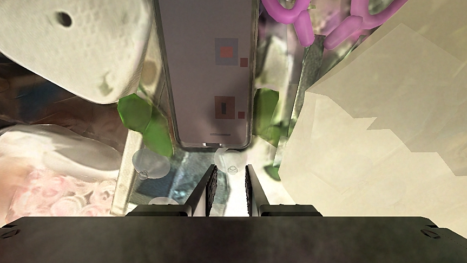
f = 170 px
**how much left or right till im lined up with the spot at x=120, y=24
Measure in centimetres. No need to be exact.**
left by 20 cm

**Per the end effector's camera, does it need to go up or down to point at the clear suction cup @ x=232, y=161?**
up

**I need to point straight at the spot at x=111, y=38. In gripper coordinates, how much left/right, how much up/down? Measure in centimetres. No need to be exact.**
left by 23 cm / up by 20 cm

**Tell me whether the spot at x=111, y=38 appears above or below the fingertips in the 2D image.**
above

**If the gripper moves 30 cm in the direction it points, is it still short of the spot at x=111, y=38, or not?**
no

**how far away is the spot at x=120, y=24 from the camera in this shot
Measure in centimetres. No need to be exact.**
31 cm

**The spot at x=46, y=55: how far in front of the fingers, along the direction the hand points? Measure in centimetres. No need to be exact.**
16 cm

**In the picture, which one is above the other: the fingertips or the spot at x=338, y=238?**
the fingertips

